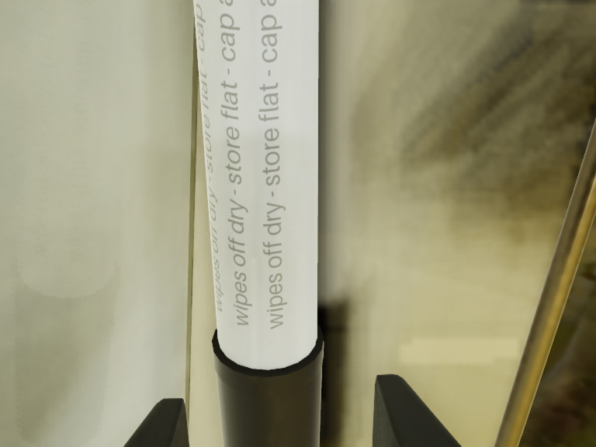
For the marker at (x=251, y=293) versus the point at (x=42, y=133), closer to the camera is the point at (x=42, y=133).
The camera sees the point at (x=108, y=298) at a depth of 12.8cm.
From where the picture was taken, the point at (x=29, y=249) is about 10.5cm away.
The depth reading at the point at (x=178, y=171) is 13.7cm.
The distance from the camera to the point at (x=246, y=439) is 14.3cm.
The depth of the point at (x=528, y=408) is 13.7cm.
